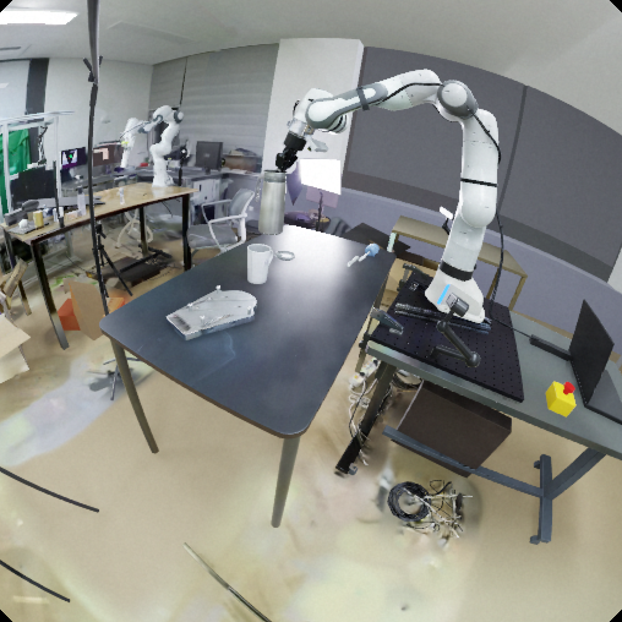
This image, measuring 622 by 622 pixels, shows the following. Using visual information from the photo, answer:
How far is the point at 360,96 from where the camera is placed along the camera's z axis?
678 millimetres

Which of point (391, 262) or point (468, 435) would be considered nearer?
point (468, 435)

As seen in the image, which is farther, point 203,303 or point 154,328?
point 203,303

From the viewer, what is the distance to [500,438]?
1.022 meters

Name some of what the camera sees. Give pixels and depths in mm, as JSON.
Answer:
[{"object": "tall silver container", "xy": [271, 187], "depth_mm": 955}, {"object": "metal mounting plate", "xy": [211, 317], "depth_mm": 807}, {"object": "white mug", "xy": [255, 269], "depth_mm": 1023}, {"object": "laptop", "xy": [590, 348], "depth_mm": 673}]

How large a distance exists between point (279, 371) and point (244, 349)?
0.118 m

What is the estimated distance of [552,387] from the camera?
2.123 ft

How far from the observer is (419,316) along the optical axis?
0.900 metres

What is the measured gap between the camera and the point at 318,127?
0.766 m

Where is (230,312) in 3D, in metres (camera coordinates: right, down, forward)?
(-0.233, 0.005, 0.841)

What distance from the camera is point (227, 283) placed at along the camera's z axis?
103.1 centimetres

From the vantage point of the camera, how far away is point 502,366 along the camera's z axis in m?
0.740

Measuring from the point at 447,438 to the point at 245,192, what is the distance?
230.1cm

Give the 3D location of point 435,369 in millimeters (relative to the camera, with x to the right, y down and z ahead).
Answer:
(327, 153, 727)

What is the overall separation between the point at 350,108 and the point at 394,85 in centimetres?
15.4

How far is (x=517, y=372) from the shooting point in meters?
0.721

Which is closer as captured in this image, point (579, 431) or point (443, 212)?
point (579, 431)

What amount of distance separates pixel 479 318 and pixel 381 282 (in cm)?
46.9
